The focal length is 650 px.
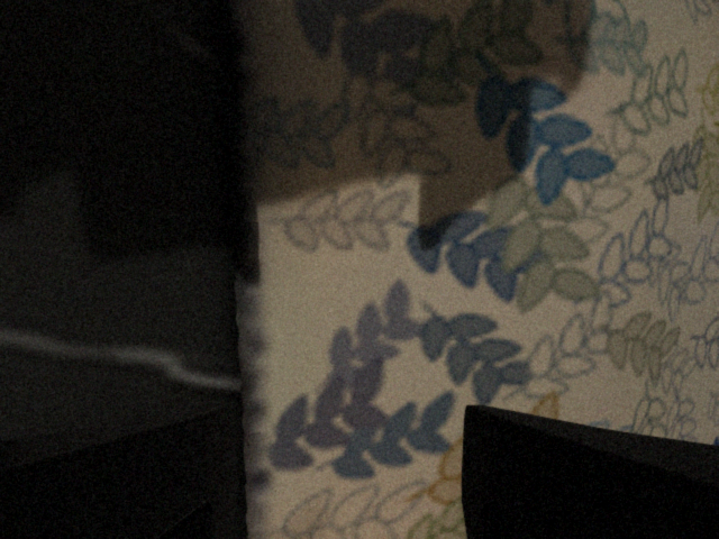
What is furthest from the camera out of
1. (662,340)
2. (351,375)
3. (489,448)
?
(662,340)

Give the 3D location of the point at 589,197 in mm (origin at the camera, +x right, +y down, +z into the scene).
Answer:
(48, -15, 136)

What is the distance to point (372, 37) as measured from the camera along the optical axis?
0.118m

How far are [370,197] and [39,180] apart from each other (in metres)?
0.057

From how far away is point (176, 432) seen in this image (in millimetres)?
62

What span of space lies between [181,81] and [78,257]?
36 mm

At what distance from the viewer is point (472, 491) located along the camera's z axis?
8.2 centimetres

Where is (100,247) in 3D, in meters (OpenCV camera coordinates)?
(-0.044, -0.004, 0.111)

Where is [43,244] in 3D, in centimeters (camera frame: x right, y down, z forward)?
(-5.2, -0.4, 10.5)

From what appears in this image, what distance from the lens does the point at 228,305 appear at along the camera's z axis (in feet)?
0.422

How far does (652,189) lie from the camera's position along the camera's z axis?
0.471ft

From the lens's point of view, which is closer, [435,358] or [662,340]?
[435,358]

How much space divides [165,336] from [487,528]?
0.071 meters

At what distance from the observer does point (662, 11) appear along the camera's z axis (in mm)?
141

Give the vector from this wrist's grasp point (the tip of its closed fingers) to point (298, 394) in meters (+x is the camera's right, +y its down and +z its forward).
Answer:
(-0.011, 0.000, 0.038)

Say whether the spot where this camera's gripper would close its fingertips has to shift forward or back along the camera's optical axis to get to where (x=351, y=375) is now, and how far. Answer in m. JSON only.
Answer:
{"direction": "forward", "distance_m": 0.042}

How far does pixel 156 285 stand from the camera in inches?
4.66

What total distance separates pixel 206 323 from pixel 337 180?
38 mm

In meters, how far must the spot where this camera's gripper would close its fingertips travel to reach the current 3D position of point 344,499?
0.053

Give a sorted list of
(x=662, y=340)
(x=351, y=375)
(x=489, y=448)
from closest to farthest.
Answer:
(x=489, y=448) → (x=351, y=375) → (x=662, y=340)

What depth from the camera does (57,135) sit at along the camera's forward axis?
10.4 centimetres

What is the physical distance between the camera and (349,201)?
124 millimetres

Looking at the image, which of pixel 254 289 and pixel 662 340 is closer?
pixel 254 289

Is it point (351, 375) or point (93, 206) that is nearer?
point (93, 206)

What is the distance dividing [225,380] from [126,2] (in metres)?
0.072

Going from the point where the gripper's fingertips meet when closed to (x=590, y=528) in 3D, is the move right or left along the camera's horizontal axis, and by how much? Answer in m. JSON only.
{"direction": "right", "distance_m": 0.017}

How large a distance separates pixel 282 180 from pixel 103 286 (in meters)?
0.037
